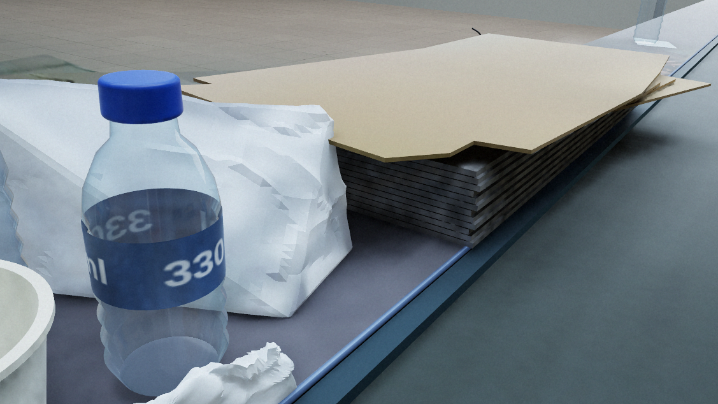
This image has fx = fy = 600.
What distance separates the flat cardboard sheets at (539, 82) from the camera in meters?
0.582 m.

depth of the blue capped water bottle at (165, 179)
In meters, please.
0.230 m.

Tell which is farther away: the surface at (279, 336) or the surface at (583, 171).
The surface at (583, 171).

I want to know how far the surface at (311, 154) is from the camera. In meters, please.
0.370 m.

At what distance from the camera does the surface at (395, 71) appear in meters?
0.601 m.

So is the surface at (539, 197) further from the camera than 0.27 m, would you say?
Yes.

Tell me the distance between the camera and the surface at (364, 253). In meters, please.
0.399 m.

